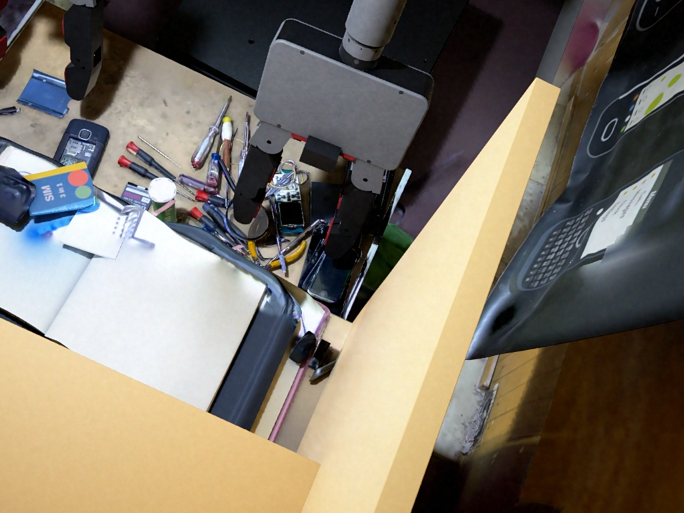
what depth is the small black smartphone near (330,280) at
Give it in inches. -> 40 inches
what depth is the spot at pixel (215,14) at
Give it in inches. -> 60 inches
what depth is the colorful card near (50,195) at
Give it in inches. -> 33 inches
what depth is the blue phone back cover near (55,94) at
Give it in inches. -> 43 inches
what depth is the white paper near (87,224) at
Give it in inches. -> 33 inches
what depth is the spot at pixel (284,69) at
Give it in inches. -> 31 inches
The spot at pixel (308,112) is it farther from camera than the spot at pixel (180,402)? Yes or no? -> yes
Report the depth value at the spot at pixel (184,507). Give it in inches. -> 22 inches
